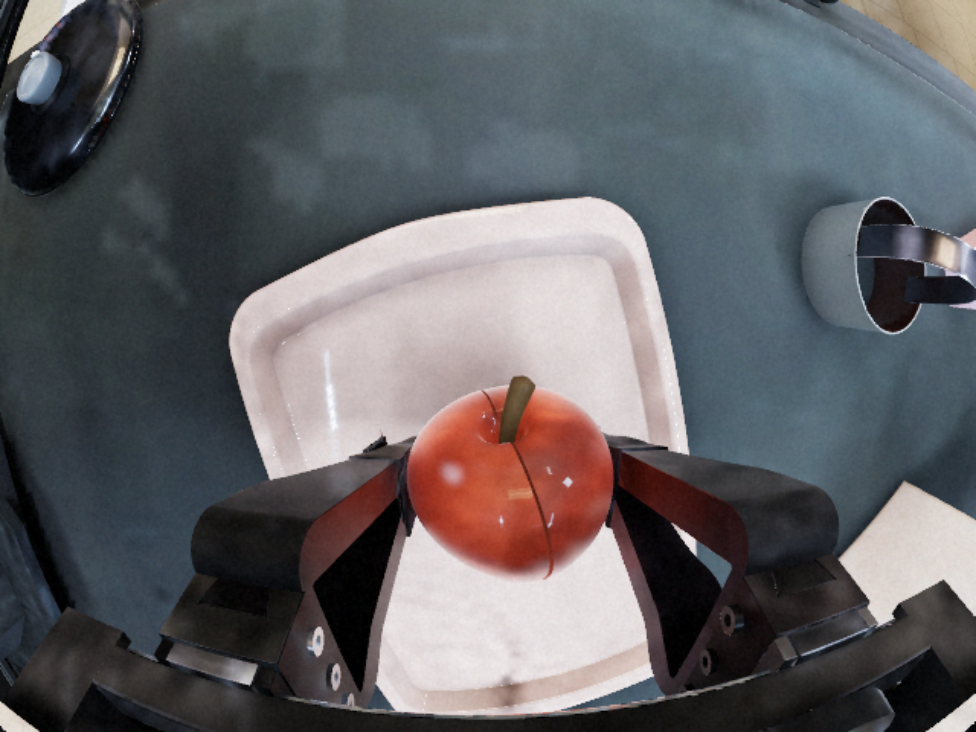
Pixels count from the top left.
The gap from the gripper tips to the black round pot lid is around 24 cm.
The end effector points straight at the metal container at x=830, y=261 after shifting 13 cm right and 6 cm up.
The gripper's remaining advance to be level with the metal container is 3 cm.
